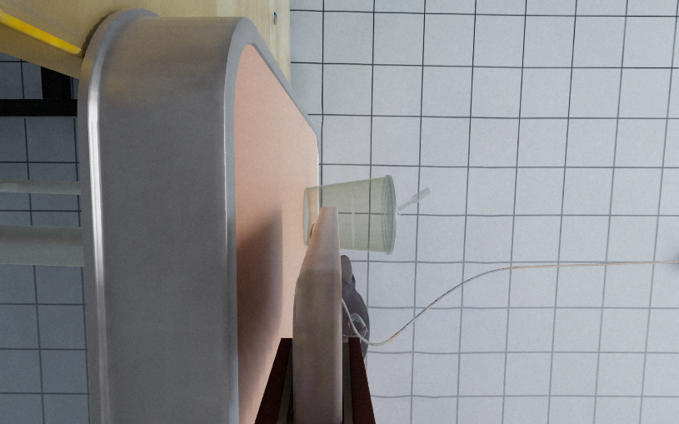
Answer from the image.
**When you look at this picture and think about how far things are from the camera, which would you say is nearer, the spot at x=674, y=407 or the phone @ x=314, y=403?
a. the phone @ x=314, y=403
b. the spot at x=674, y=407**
a. the phone @ x=314, y=403

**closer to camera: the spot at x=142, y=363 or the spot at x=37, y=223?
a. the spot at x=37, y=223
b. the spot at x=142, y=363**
b. the spot at x=142, y=363

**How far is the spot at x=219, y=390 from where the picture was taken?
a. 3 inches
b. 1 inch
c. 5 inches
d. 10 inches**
c. 5 inches

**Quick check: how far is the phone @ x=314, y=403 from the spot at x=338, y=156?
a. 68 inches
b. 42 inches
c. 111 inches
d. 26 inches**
d. 26 inches

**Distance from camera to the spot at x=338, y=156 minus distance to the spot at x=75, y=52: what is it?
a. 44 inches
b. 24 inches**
b. 24 inches

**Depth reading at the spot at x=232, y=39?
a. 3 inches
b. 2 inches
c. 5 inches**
c. 5 inches

